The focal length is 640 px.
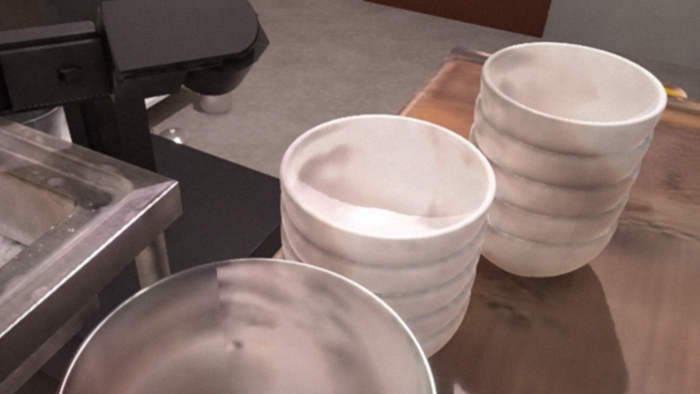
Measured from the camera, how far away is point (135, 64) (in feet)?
2.131

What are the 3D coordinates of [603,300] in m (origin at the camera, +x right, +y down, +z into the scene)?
(0.183, 0.075, 0.477)

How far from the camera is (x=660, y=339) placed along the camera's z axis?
0.451 metres

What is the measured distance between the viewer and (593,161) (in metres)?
0.390

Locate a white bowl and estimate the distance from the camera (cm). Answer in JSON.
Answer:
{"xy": [411, 191], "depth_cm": 40.5}

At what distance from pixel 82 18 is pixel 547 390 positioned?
977 millimetres

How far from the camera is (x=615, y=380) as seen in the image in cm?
42.1

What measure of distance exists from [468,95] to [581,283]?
0.285 m

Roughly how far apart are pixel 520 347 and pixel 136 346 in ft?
0.873

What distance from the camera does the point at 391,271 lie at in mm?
321

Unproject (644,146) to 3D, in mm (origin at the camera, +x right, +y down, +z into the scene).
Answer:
(179, -31, 404)

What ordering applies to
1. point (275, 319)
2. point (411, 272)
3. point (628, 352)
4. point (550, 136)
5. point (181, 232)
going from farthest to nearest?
point (181, 232) → point (628, 352) → point (550, 136) → point (411, 272) → point (275, 319)

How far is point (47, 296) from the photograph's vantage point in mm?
563

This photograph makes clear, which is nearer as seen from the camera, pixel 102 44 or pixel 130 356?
pixel 130 356

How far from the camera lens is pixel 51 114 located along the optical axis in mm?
1727

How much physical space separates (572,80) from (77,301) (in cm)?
47.7

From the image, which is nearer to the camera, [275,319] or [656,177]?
[275,319]

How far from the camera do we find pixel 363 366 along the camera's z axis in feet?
0.963
